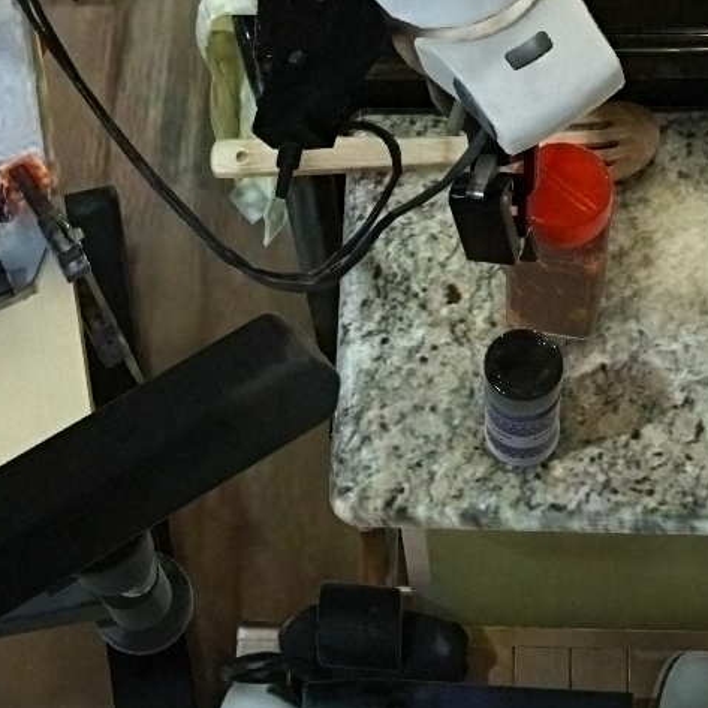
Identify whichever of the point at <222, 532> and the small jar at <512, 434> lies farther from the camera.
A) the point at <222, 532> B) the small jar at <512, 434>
A

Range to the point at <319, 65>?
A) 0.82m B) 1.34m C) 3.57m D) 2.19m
A

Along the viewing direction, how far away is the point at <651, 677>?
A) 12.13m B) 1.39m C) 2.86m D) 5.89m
B

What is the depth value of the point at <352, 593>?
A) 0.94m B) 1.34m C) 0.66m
B

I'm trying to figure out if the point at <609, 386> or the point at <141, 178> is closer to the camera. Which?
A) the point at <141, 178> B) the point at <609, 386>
B

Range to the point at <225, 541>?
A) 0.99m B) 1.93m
B

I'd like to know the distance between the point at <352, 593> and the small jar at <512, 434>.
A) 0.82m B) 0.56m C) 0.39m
C

